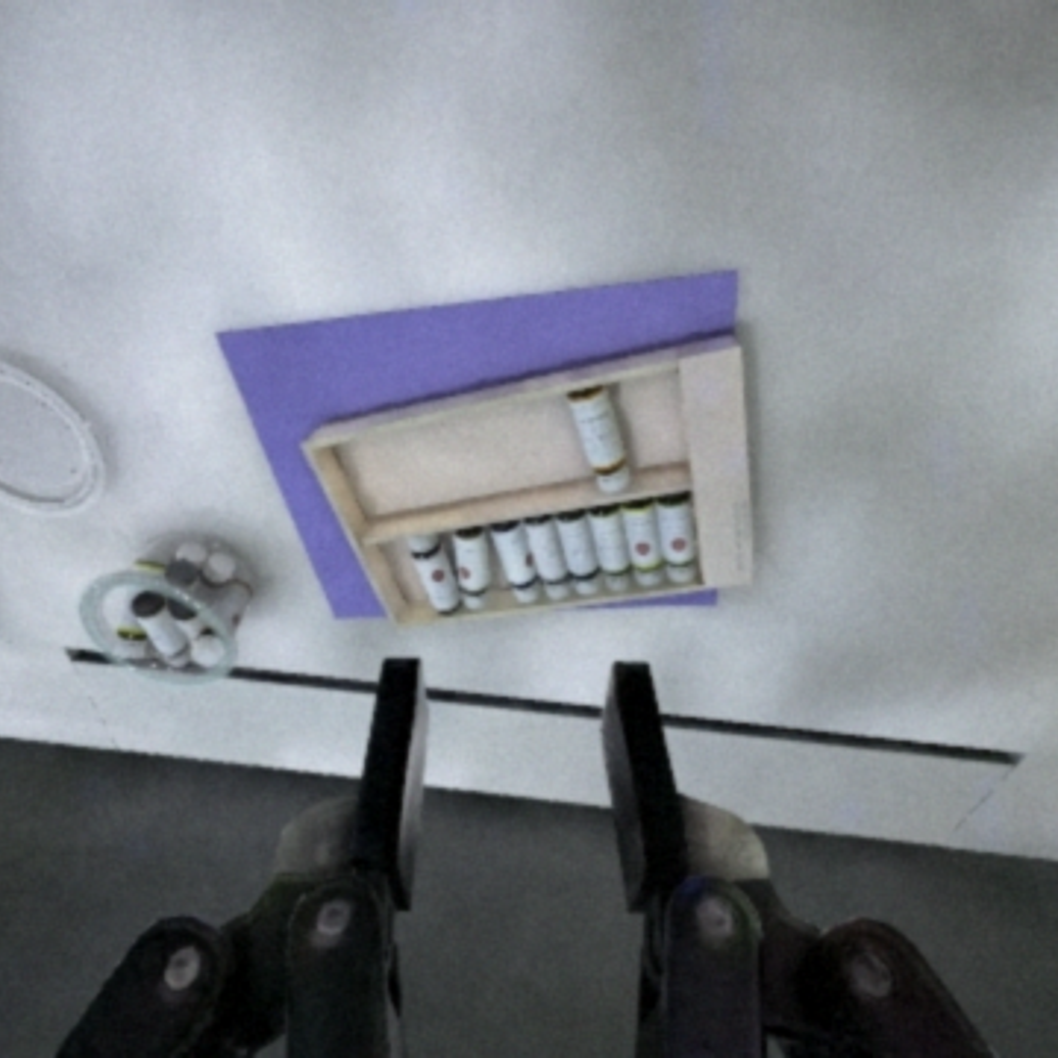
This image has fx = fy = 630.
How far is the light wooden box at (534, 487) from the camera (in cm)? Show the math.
Actual size: about 28.8 cm
Edge pixels: (335, 515), (748, 458)
Size in pixels = sqrt((748 - 335)^2 + (515 - 458)^2) = 417 px
Depth = focal length * actual size / size in pixels = 630 * 28.8 / 417 = 43.5 cm
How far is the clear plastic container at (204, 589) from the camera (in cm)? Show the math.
Actual size: about 12.7 cm
Edge pixels: (143, 678), (184, 532)
Size in pixels = sqrt((184 - 143)^2 + (678 - 532)^2) = 152 px
Depth = focal length * actual size / size in pixels = 630 * 12.7 / 152 = 52.6 cm
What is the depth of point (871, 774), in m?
0.621
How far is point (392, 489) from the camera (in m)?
0.469
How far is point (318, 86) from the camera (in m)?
0.327
